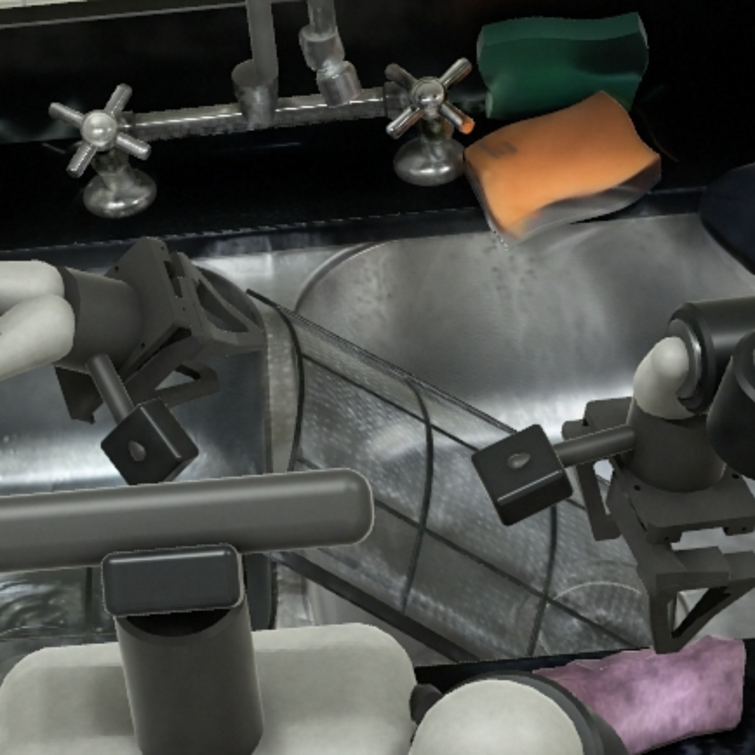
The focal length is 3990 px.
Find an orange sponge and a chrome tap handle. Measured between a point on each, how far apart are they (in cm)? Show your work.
Orange sponge: pixel (533, 157), depth ≈ 257.2 cm
Chrome tap handle: pixel (437, 101), depth ≈ 249.2 cm
Gap across the image ≈ 7.2 cm
Depth gap = 257.2 - 249.2 = 8.0 cm
Total distance = √(gap across the image² + depth gap²) = √(7.2² + 8.0²) = 10.8 cm
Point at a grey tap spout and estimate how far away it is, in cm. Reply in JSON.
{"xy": [327, 56], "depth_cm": 231.7}
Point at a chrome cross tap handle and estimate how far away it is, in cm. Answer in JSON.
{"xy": [93, 129], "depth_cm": 250.5}
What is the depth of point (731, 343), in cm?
202.2
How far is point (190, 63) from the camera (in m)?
2.624
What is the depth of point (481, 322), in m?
2.637
